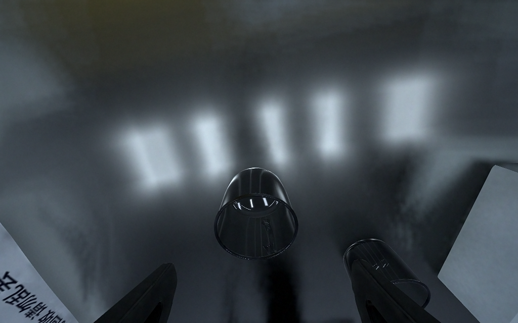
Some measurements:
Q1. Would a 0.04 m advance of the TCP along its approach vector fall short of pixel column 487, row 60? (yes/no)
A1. yes

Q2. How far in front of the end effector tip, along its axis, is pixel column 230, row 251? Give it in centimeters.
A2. Looks like 3.0 cm.

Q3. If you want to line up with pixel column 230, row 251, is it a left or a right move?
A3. Left, that's it.

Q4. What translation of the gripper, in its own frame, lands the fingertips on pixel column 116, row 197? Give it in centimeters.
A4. The hand-frame displacement from the fingertips to pixel column 116, row 197 is 12.8 cm to the left, 1.0 cm down and 7.7 cm forward.

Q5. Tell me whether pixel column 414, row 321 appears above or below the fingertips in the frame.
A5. In the frame, pixel column 414, row 321 is below the fingertips.

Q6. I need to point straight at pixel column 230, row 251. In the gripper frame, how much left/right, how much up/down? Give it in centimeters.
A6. It's 2.2 cm to the left and 2.2 cm down in the gripper's frame.

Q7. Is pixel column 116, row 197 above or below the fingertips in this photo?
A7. In the photo, pixel column 116, row 197 is above the fingertips.

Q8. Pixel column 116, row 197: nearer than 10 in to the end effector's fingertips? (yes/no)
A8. yes

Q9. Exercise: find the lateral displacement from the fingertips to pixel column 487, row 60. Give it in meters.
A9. Should be 0.156 m to the right.

